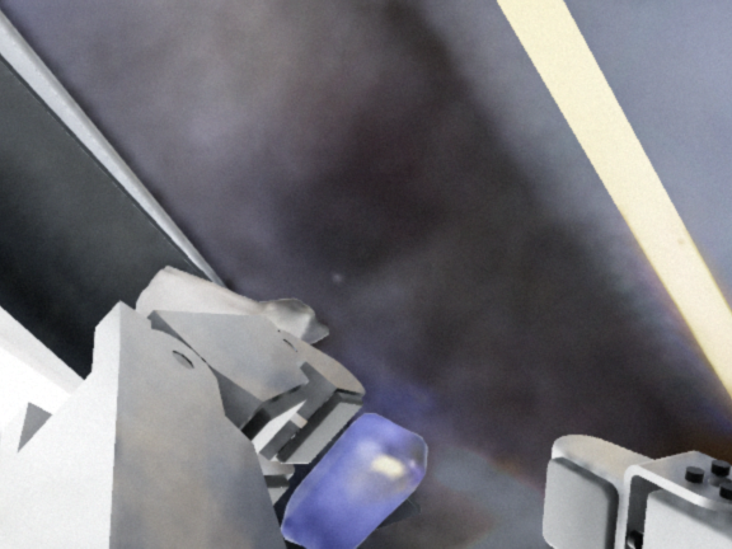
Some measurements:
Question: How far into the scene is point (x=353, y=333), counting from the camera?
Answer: ~1.63 m

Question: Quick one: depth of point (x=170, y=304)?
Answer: ~1.33 m

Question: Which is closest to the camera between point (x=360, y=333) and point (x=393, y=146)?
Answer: point (x=393, y=146)

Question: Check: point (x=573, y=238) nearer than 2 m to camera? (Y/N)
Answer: Y

